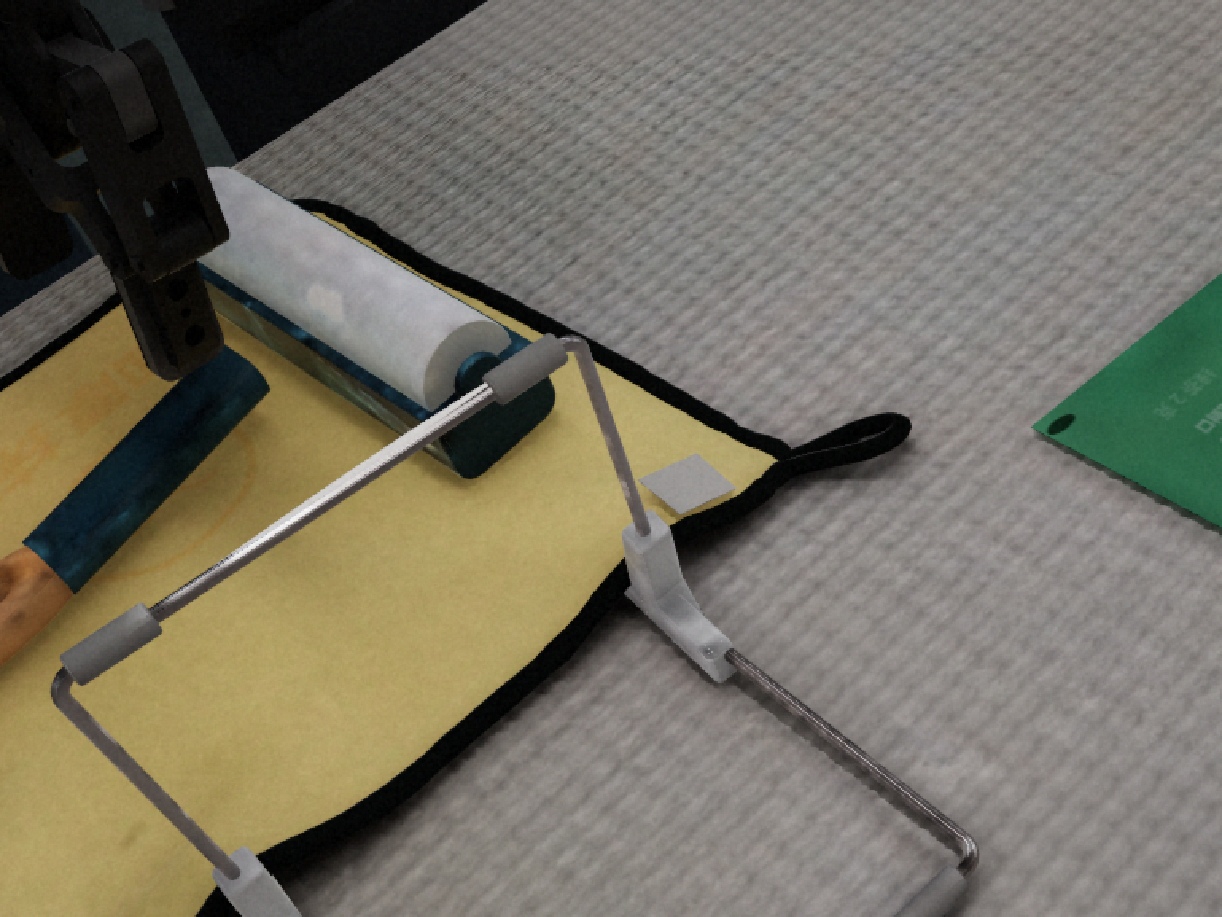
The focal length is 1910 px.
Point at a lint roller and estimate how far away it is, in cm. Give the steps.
Position in the image: (414, 341)
Edge pixels: (312, 335), (365, 245)
Span in the image = sqrt((365 - 312)^2 + (335 - 245)^2) = 104 px
True span ≈ 3.5 cm
Depth = focal length * true span / span in the image = 1910 * 3.5 / 104 = 64.3 cm
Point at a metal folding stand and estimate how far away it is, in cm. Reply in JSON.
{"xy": [264, 898], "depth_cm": 48.8}
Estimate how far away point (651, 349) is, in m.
0.65
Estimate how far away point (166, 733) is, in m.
0.57
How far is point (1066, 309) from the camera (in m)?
0.62
